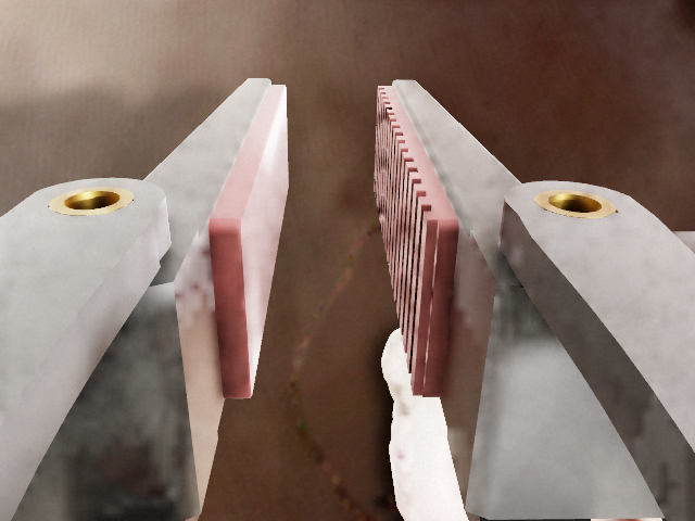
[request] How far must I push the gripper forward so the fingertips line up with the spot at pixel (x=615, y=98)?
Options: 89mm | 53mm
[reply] 53mm
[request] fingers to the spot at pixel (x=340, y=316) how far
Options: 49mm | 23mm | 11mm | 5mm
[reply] 49mm
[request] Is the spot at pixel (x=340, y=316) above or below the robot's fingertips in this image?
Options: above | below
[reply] below
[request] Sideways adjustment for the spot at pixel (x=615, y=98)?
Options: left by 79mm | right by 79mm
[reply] right by 79mm
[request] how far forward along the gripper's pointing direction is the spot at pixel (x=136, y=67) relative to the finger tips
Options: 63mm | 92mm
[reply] 63mm
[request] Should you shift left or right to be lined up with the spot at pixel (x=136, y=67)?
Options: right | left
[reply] left
